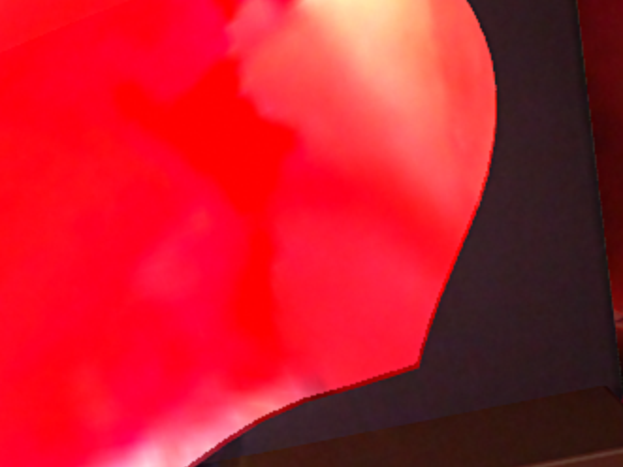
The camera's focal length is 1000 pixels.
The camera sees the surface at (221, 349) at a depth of eight centimetres.
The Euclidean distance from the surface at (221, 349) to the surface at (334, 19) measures four centimetres.
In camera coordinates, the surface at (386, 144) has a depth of nine centimetres.
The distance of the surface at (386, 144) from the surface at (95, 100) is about four centimetres.
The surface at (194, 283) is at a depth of eight centimetres.
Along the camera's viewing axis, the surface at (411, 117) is nine centimetres out.
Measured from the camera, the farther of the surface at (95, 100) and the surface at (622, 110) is the surface at (622, 110).
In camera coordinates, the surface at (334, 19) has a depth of ten centimetres.
